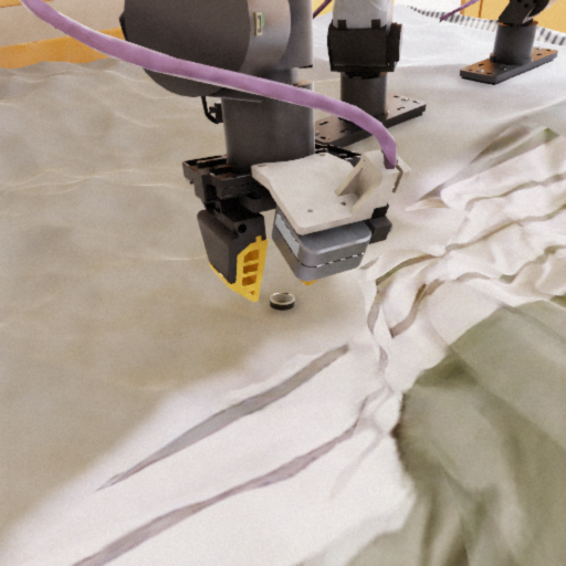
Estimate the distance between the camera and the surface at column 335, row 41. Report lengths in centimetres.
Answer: approx. 59.4 centimetres
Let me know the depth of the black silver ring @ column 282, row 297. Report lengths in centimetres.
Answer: approx. 42.5 centimetres
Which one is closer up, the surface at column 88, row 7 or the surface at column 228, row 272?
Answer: the surface at column 228, row 272
